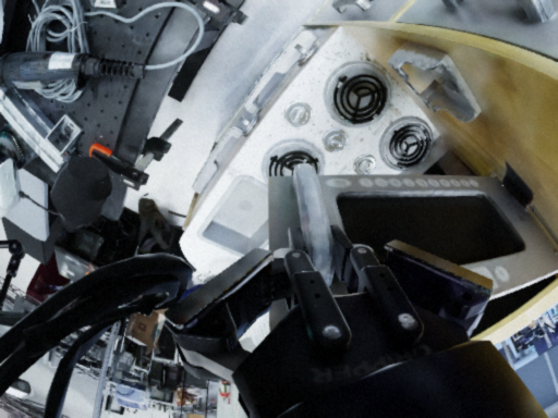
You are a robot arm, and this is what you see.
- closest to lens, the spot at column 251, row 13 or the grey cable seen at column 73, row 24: the grey cable seen at column 73, row 24
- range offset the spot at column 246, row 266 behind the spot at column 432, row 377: 2.9 in
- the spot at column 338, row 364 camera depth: 2.4 in
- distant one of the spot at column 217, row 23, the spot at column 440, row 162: the spot at column 217, row 23
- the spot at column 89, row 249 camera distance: 41.3 in
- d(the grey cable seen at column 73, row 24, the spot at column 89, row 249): 48.2 in
